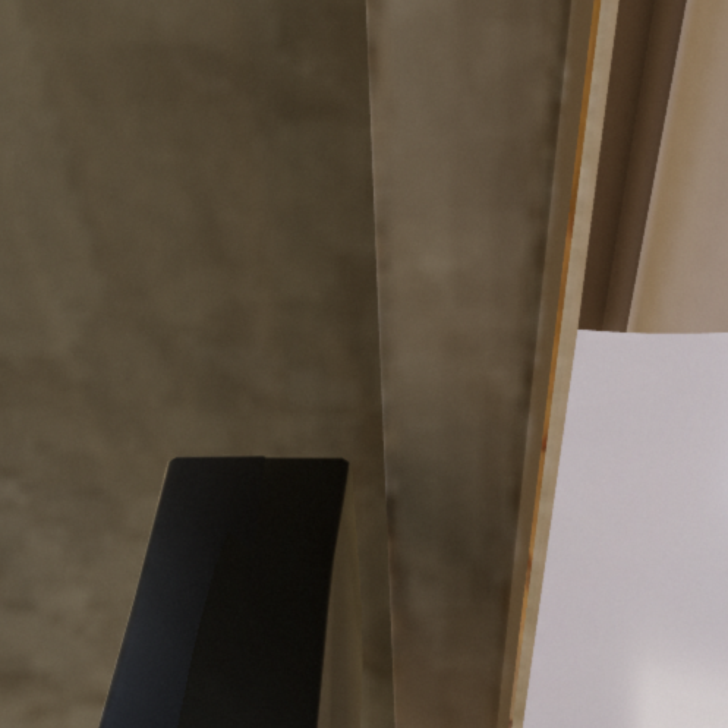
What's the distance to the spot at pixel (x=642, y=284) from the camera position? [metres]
0.269 m
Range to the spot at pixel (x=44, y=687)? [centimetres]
52.0 cm
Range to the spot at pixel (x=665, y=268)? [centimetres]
21.0 cm
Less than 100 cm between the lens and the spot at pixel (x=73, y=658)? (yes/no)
Yes
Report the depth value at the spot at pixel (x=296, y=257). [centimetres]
29.3 cm
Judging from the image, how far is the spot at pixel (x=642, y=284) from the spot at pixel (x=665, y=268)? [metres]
0.060 m
